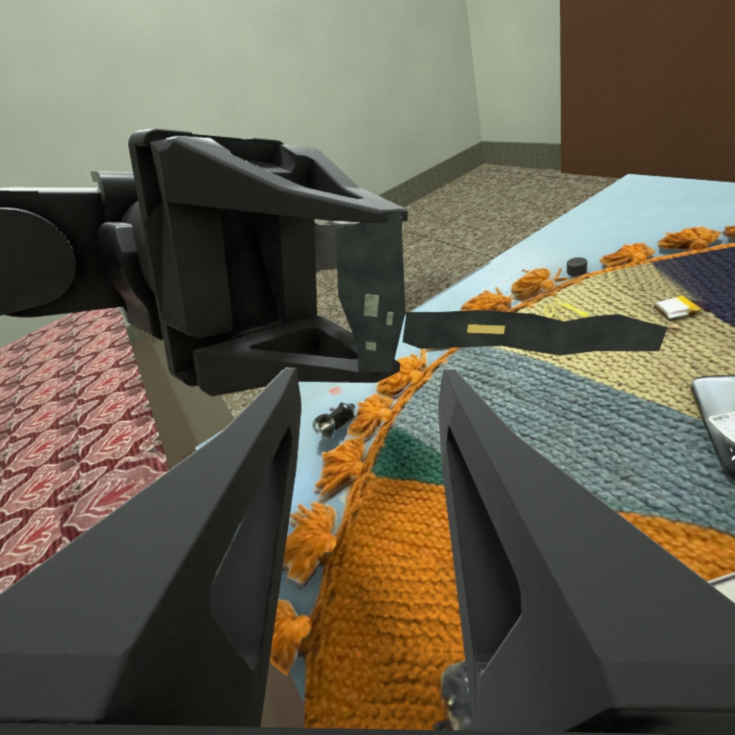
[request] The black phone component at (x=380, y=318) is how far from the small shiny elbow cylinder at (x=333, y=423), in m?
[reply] My estimate is 0.169m.
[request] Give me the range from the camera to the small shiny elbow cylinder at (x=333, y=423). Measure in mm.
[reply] Looks like 296mm.
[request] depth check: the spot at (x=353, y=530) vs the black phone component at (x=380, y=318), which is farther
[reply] Farther: the spot at (x=353, y=530)
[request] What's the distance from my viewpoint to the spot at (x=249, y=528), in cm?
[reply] Maybe 9.5cm.
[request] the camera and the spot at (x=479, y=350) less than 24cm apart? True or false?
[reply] false
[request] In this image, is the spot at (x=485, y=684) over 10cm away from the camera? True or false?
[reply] false
